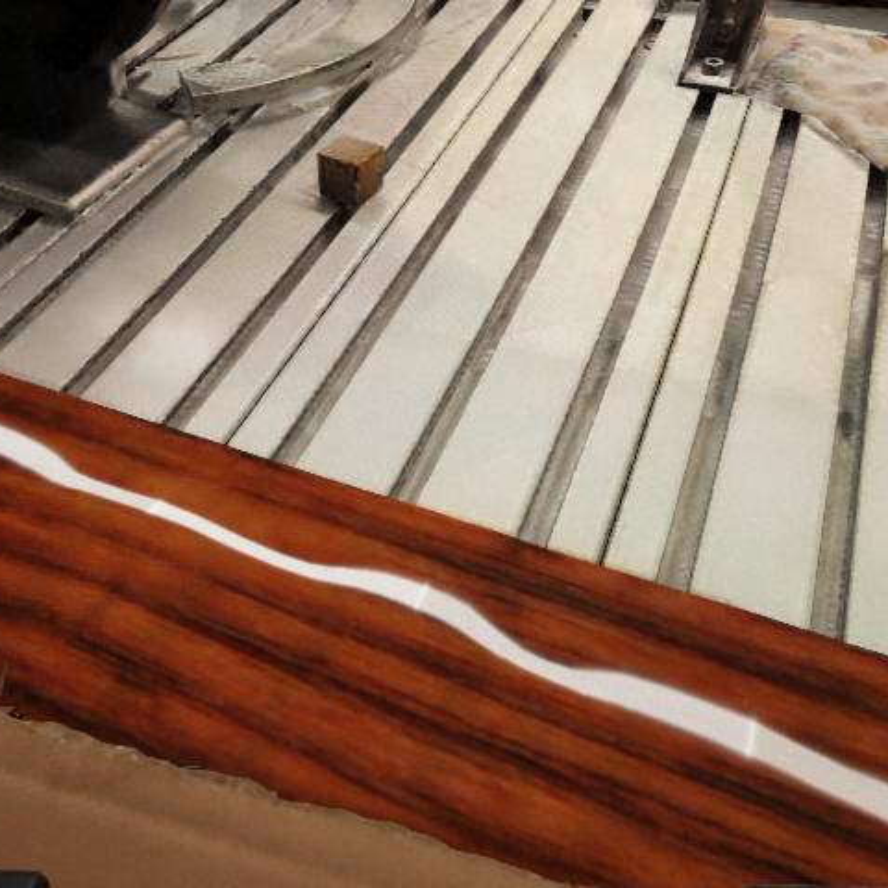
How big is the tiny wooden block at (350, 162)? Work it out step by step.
Real size ~ 2.9 cm
Endpoints: (350, 135), (350, 205)
Apparent size = 205 - 135 = 70 px
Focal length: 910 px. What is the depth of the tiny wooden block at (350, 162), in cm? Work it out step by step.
Depth = focal length * real size / apparent size = 910 * 2.9 / 70 = 37.7 cm
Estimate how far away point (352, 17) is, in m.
0.481
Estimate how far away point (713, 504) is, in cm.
26.8
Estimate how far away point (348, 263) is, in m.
0.353
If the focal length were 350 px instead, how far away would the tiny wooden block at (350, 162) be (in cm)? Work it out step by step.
Depth = focal length * real size / apparent size = 350 * 2.9 / 70 = 14.5 cm
